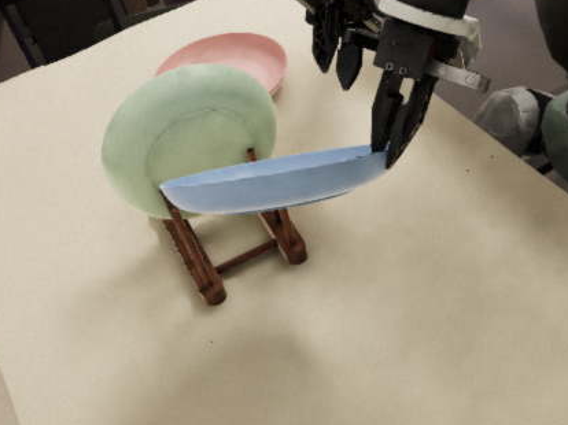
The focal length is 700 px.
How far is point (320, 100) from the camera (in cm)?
93.5
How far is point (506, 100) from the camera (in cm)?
101.9
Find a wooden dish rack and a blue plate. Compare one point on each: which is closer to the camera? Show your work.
Wooden dish rack: at (213, 295), depth ≈ 70.9 cm
Blue plate: at (187, 193), depth ≈ 49.5 cm
Comparison: 49.5 < 70.9
Closer: blue plate
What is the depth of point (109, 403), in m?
0.659
